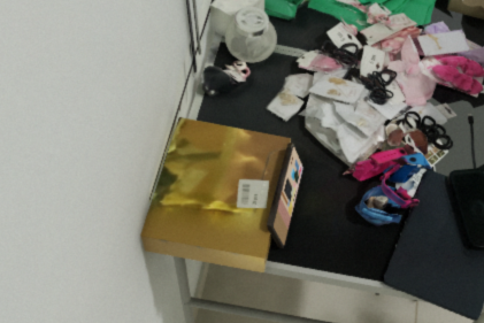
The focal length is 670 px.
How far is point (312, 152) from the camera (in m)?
1.163
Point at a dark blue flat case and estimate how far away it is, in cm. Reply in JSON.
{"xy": [437, 254], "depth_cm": 108.2}
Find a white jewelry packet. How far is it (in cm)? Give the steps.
Location: (344, 87)
Endpoints: (317, 82), (359, 95)
Apparent span = √((359 - 317)² + (95 - 82)²) = 44 px
True span ≈ 8.3 cm
Depth = focal length · true span / apparent span = 670 · 8.3 / 44 = 126.4 cm
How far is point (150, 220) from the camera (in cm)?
100.3
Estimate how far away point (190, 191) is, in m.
1.035
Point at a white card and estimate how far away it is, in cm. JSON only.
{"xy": [428, 43], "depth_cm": 126.1}
